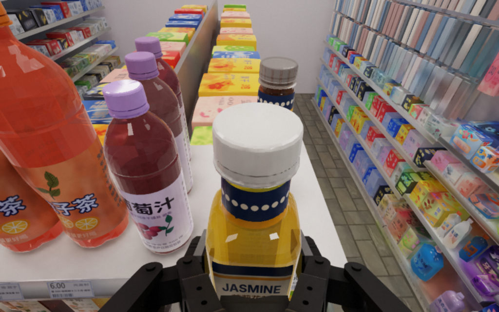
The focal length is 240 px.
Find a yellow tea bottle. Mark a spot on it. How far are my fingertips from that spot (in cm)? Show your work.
Where the fingertips would meet: at (252, 242), depth ≈ 17.8 cm
Yellow tea bottle: at (241, 217), depth ≈ 12.4 cm
Ahead = object depth − fingertip depth = 12.4 − 17.8 = -5.4 cm
Right of the fingertips ≈ -0.6 cm
Down from the fingertips ≈ -3.2 cm
Total distance = √(ahead² + right² + down²) = √((-5.4)² + (-0.6)² + (-3.2)²) = 6.3 cm
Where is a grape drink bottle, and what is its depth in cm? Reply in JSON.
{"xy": [154, 204], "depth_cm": 23.8}
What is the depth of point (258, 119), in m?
0.110
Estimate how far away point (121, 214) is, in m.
0.306
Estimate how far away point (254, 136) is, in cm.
9.9
